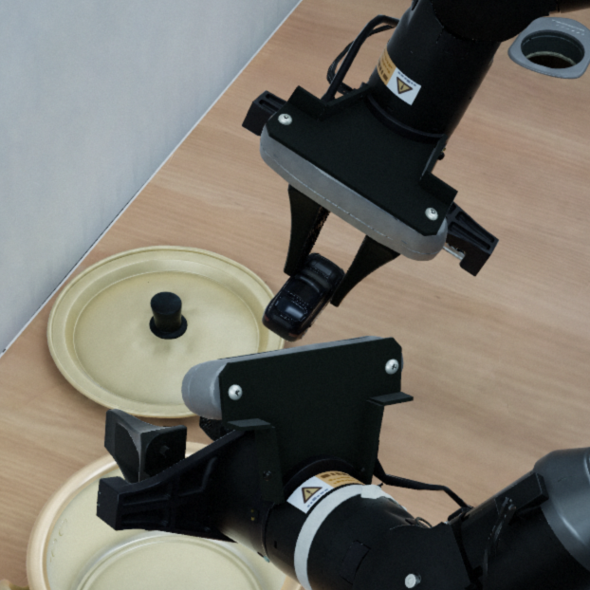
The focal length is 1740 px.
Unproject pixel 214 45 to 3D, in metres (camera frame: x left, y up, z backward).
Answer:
(0.064, 0.200, -1.390)

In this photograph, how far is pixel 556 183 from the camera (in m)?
1.37

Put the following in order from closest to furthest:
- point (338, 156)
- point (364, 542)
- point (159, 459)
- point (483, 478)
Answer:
point (364, 542), point (159, 459), point (338, 156), point (483, 478)

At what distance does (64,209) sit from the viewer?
1.24 meters

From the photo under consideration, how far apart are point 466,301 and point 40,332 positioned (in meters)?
0.31

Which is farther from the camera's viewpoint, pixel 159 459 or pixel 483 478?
pixel 483 478

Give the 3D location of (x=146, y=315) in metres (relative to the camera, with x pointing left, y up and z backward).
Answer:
(0.105, -0.014, -1.234)

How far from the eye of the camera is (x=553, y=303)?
4.186 ft

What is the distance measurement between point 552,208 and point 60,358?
0.41m

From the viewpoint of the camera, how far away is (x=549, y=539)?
723 mm

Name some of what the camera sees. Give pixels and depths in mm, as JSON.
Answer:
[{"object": "black toy car", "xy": [294, 308], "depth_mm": 1030}]

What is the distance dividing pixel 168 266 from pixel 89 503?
263mm

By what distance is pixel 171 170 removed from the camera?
53.77 inches

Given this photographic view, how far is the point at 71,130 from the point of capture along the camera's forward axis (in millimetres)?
1208

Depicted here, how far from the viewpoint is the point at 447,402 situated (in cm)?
120.3

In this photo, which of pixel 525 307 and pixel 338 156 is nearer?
pixel 338 156

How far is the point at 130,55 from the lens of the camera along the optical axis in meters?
1.25

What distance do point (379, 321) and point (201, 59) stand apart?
273 millimetres
